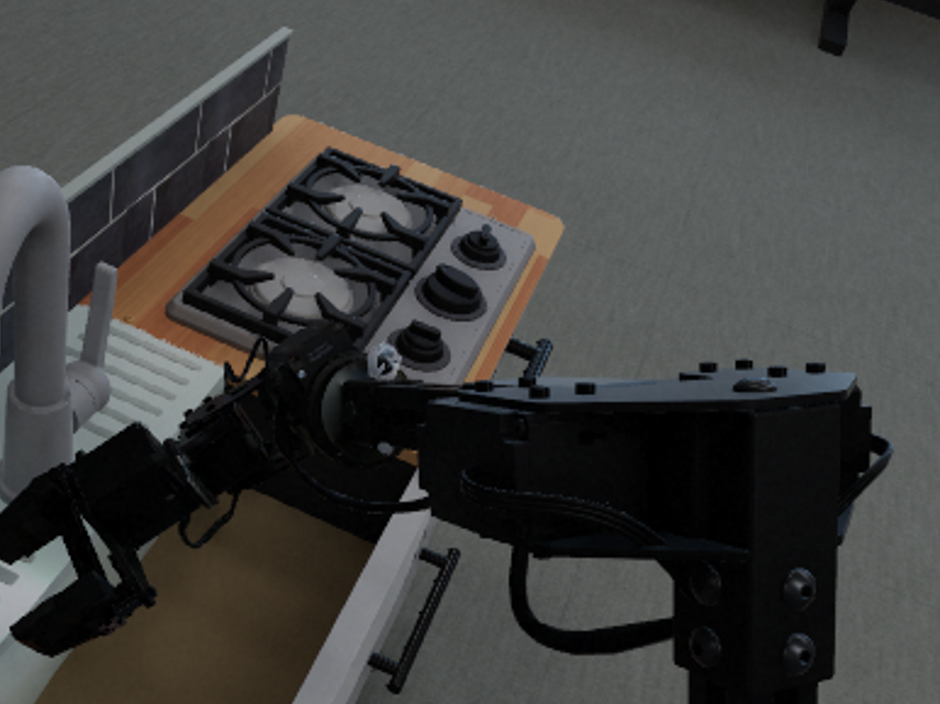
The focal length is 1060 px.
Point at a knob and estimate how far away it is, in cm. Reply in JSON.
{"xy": [446, 293], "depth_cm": 81.2}
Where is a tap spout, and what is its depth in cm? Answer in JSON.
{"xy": [23, 222], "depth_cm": 44.3}
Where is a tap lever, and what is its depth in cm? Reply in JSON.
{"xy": [103, 305], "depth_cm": 60.0}
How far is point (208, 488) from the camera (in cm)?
49.7
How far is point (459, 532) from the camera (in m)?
1.411
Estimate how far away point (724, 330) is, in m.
1.912
